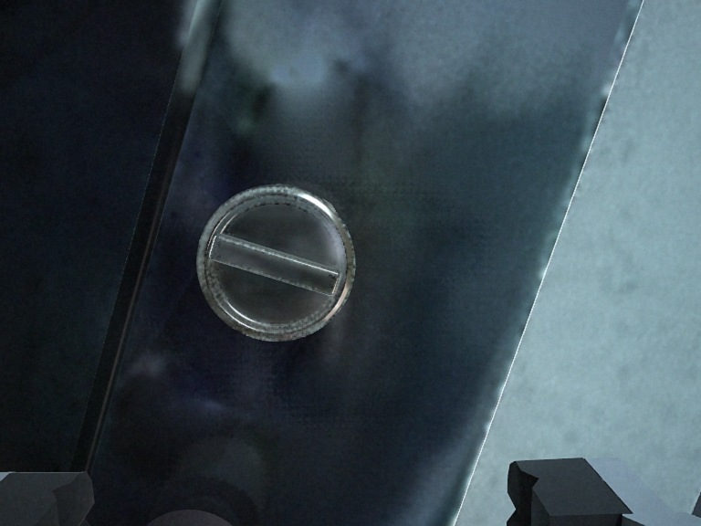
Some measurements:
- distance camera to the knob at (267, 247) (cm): 16.4
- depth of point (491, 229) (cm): 21.0
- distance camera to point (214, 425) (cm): 21.7
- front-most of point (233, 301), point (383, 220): point (233, 301)
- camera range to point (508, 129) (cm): 20.5
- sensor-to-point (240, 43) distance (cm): 19.9
